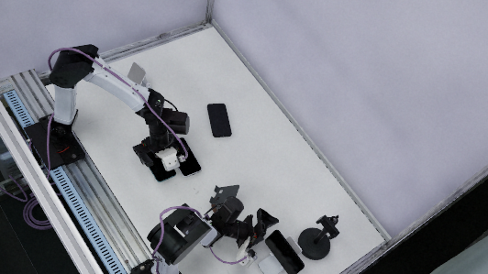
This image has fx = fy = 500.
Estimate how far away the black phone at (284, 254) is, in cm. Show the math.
Physical span ≈ 14.9 cm
Endpoints: (270, 234), (298, 272)
Apparent span = √((298 − 270)² + (272 − 234)²) = 47 px
Depth = focal length × physical span ÷ apparent span = 500 × 14.9 ÷ 47 = 158.5 cm
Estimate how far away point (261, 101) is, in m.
1.955
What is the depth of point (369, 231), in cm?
177.9
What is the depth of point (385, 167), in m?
1.635
